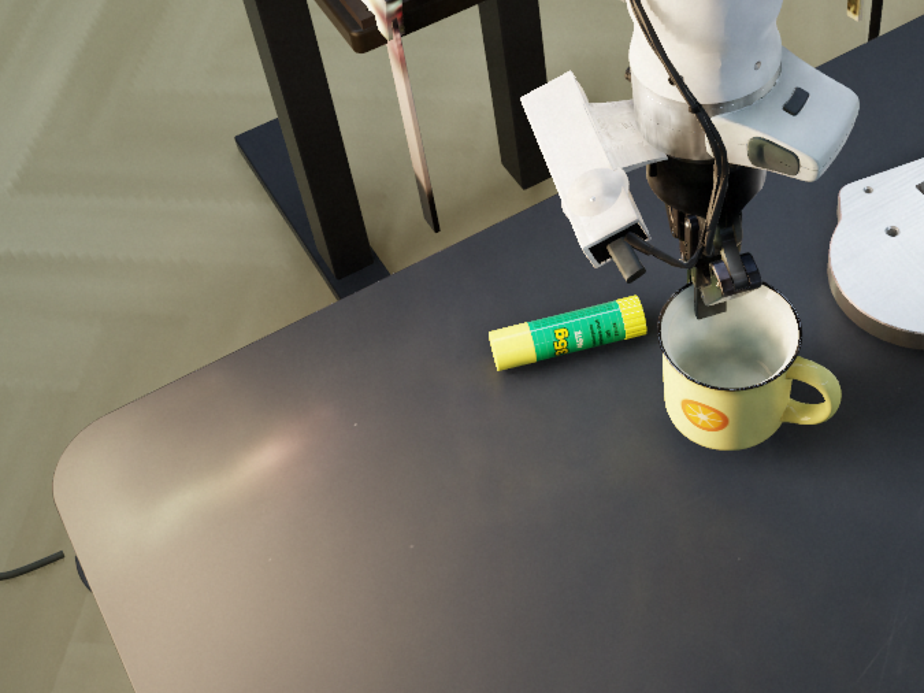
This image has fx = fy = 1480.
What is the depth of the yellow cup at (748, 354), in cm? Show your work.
Actual size ≈ 9.8 cm
Endpoints: (664, 383), (802, 336)
Size in pixels = √((802 - 664)² + (383 - 336)²) = 146 px
Depth = focal length × actual size / size in pixels = 1480 × 9.8 / 146 = 99.3 cm
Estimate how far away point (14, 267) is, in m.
2.207
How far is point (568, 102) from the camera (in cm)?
90.2
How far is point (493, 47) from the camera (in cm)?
202.4
